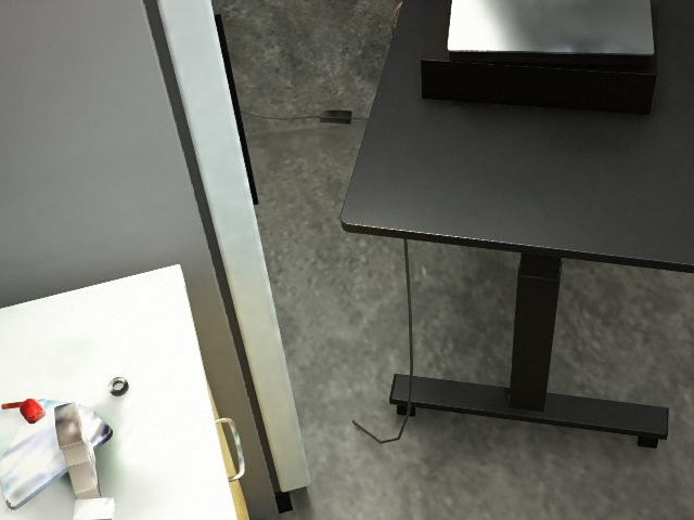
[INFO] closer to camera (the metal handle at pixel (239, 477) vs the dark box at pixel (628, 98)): The metal handle.
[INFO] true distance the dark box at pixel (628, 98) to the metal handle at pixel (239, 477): 0.93 m.
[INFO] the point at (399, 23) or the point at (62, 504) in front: The point at (62, 504).
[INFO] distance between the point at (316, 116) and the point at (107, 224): 1.58 m.
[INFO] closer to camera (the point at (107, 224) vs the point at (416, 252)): The point at (107, 224).
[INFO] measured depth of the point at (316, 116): 3.12 m.
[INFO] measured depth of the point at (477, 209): 1.81 m.
